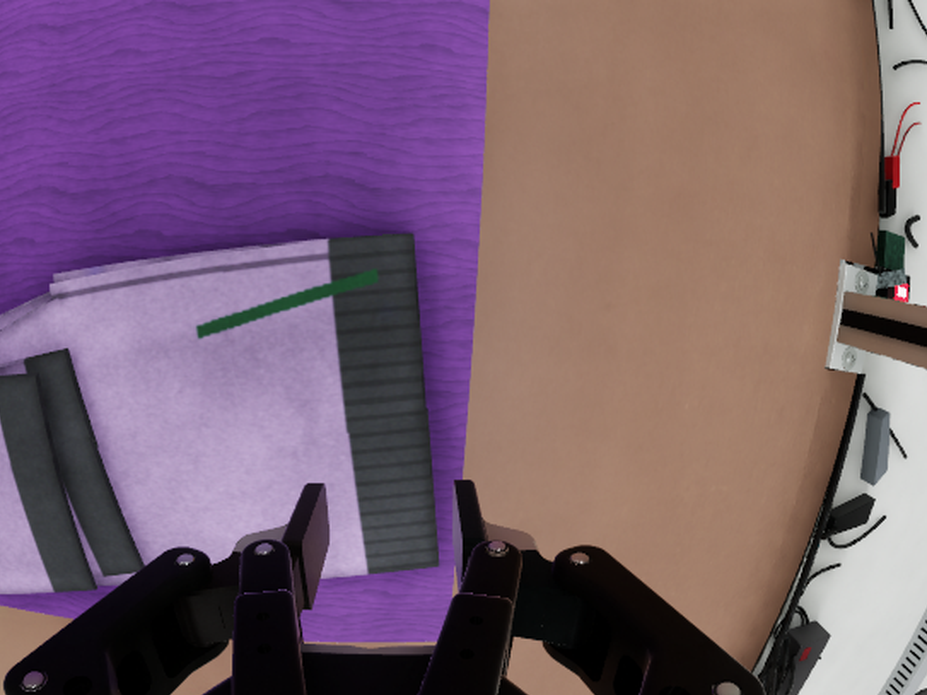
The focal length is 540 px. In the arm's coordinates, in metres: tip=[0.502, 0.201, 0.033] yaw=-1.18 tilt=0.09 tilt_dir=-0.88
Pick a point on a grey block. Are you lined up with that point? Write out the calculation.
Grey block: pixel (873, 468)
Spot straight below the gripper: (384, 450)
Error right in the image ≈ 0.422 m
Error up in the image ≈ -0.078 m
Image right, in the arm's axes = (cos(yaw), sin(yaw)) = (cos(-1.18), sin(-1.18)) = (0.381, -0.925)
Image up, in the arm's axes = (-sin(yaw), cos(yaw)) = (0.925, 0.381)
Move = error right * image right + error up * image up = 0.422 * (0.381, -0.925) + (-0.078) * (0.925, 0.381) = (0.089, -0.420) m
Target = tip + move = (0.502, 0.201) + (0.089, -0.420) = (0.591, -0.219) m
Length of the move = sqrt(0.089^2 + (-0.420)^2) = 0.429 m
Lined up (within 0.02 m)? 0.429 >= 0.02, so no
